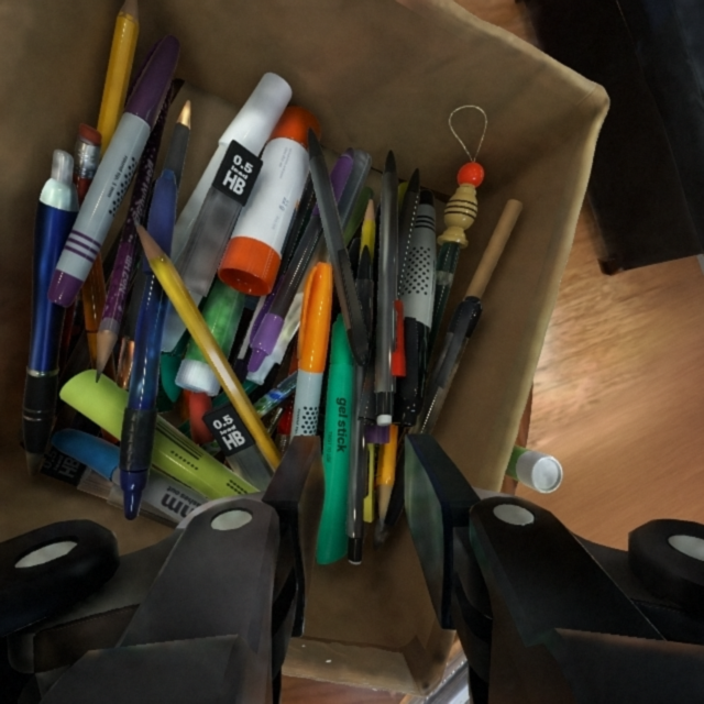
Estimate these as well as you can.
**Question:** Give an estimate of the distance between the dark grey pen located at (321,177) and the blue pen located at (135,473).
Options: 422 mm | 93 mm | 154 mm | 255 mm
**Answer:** 154 mm

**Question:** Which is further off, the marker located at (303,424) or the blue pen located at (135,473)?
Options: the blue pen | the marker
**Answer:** the marker

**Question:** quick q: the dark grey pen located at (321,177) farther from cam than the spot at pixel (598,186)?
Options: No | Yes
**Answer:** No

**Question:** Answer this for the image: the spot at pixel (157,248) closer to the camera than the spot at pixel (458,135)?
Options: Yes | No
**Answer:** Yes

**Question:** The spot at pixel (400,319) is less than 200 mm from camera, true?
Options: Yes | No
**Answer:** Yes

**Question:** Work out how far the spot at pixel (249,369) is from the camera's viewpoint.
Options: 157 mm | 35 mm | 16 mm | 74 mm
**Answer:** 157 mm

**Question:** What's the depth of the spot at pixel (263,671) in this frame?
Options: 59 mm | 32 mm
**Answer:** 32 mm

